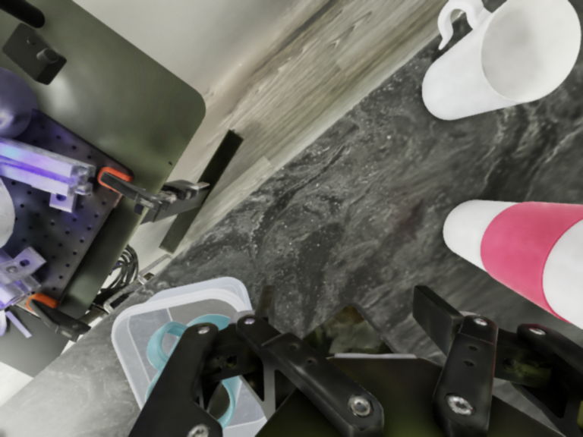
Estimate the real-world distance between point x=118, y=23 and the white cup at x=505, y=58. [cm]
134.9 cm

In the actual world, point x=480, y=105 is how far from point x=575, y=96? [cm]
15.9 cm

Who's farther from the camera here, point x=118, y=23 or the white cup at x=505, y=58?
Point x=118, y=23

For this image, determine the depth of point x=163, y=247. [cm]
108.7 cm

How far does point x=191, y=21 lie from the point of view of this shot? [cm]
99.0 cm

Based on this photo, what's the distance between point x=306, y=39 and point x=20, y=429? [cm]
131.0 cm

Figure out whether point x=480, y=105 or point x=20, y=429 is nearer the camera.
Point x=480, y=105

